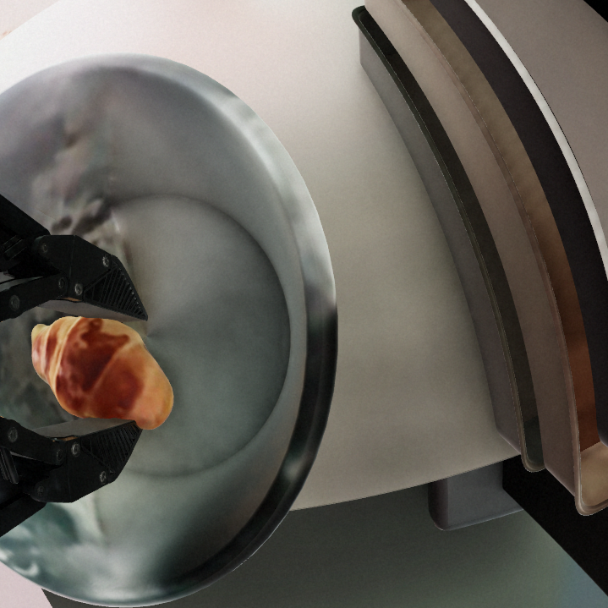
(1) Say whether the spot at pixel (202,291) sits closer to the lens than the croissant located at (79,366) does. Return a boolean.
Solution: false
(2) What's the distance from my viewpoint to the spot at pixel (495,384)?
Solution: 28.8cm
(3) Please tell me the depth of the spot at pixel (600,295) as seen from the camera.
Solution: 15.2cm
(4) The spot at pixel (178,245) or the spot at pixel (563,508): which one is nearer the camera?
Solution: the spot at pixel (178,245)
(5) For this image, determine the depth of the spot at pixel (13,178).
Solution: 14.9cm
(6) How much distance lies between the spot at pixel (202,291) and the croissant located at (79,366), point to point?
Solution: 8.5cm
(7) The spot at pixel (495,384) and the spot at pixel (178,245): distance?
Solution: 27.3cm
(8) How much is the distance from the spot at pixel (119,529) to the spot at pixel (563,508)?
Solution: 85.1cm
